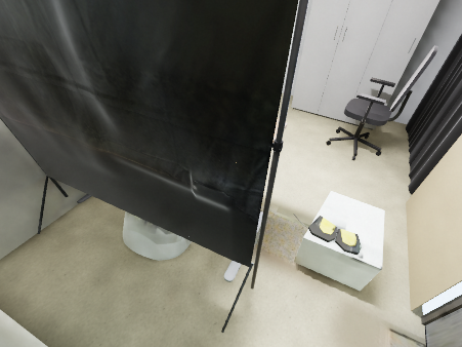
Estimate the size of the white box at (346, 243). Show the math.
True size ≈ 59.4 cm
Opposite edges: (331, 278), (364, 203)
Apparent size = sqrt((364 - 331)^2 + (278 - 203)^2) = 82 px
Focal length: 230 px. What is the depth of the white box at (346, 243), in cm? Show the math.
Depth = focal length * true size / apparent size = 230 * 59.4 / 82 = 166.6 cm
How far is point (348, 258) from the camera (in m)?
1.40
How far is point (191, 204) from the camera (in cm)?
107.1
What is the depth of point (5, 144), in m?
1.38
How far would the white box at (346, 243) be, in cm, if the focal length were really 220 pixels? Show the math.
Depth = focal length * true size / apparent size = 220 * 59.4 / 82 = 159.4 cm
